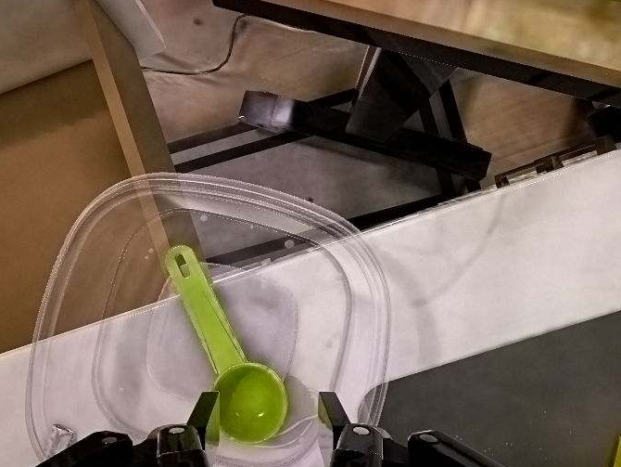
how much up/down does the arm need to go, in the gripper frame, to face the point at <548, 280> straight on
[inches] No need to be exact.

2 in up

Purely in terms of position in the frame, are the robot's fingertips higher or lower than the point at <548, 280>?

lower

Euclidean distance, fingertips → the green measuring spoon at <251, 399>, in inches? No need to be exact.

3 in

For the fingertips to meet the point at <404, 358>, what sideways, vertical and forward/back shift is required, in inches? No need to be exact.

3 in right, 0 in up and 3 in forward

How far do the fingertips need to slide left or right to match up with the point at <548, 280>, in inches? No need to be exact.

6 in right

